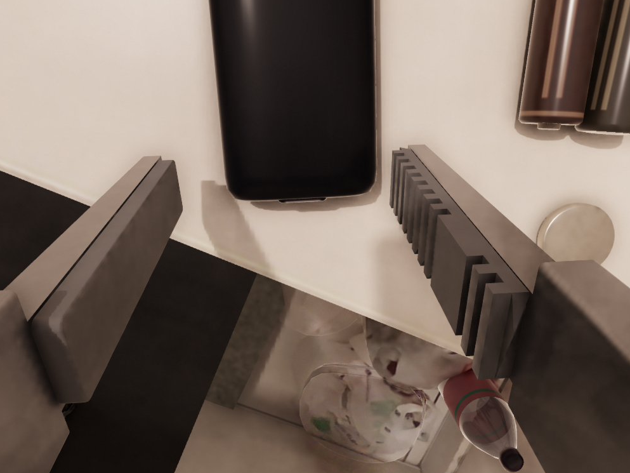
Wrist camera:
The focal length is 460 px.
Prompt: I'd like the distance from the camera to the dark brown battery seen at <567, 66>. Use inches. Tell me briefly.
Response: Around 4.1in.

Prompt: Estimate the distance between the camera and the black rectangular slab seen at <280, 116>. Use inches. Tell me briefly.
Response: Approximately 3.9in.

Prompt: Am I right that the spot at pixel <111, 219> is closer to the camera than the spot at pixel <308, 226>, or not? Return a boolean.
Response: True

